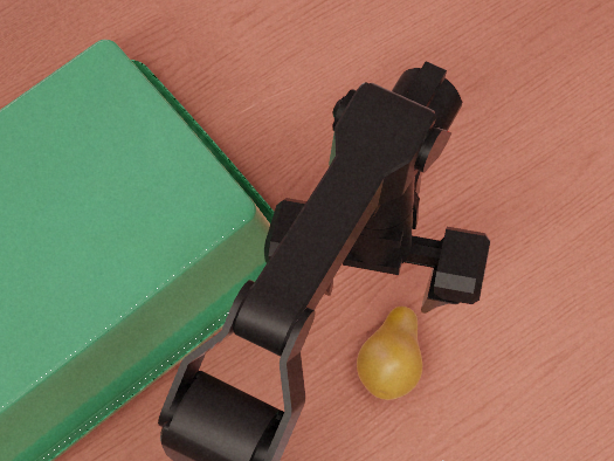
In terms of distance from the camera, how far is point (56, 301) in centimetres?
120.1

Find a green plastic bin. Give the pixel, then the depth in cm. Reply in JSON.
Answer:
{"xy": [96, 234], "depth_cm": 122.0}

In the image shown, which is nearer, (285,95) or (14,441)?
(14,441)

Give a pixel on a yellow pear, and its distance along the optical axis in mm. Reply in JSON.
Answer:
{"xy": [381, 373], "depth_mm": 1235}

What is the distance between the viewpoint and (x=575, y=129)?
1.373 meters

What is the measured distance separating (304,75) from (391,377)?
14.04 inches

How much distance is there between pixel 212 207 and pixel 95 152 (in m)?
0.123

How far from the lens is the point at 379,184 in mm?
940

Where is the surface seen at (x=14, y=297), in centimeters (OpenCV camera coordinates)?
(-26.0, 6.0, 120.4)

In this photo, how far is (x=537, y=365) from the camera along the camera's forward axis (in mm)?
1291

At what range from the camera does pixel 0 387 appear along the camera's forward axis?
1177 millimetres

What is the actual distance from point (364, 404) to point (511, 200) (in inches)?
10.22

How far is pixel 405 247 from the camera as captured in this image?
1.095m

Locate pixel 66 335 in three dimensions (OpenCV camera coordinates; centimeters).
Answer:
(-21.2, 9.2, 119.0)

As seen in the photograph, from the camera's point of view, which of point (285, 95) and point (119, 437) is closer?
point (119, 437)

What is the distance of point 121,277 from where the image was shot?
120.5 cm

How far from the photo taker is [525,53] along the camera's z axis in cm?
140.5

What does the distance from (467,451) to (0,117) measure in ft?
1.781

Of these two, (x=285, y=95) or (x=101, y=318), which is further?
(x=285, y=95)
